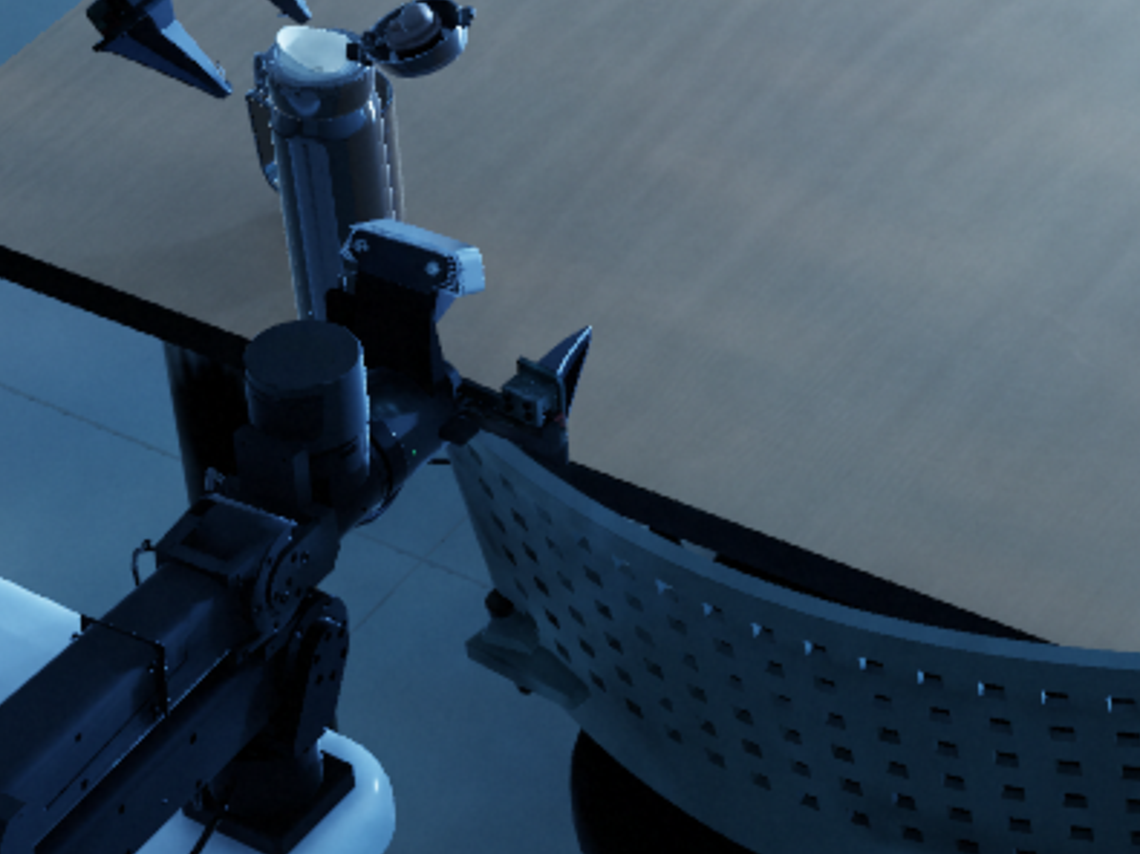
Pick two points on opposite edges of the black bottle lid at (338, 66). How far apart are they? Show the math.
True size: about 13.0 cm
Edge pixels: (254, 84), (467, 39)
Apparent size = sqrt((467 - 254)^2 + (84 - 39)^2) = 218 px
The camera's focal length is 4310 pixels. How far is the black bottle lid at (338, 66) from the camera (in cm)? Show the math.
Depth = focal length * true size / apparent size = 4310 * 13.0 / 218 = 257.0 cm
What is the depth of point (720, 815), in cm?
254.1
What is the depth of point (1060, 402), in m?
2.490
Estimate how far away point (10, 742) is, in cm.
206.4
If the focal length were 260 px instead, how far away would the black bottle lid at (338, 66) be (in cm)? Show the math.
Depth = focal length * true size / apparent size = 260 * 13.0 / 218 = 15.5 cm
